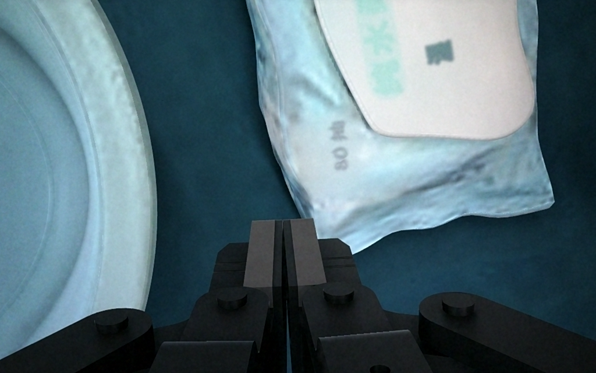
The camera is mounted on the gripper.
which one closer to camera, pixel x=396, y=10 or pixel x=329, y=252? Pixel x=329, y=252, it seems.
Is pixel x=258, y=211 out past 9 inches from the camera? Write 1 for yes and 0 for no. 1
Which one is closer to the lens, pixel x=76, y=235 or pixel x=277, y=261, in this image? That would be pixel x=277, y=261.
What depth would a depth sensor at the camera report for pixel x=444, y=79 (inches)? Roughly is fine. Around 10 inches.
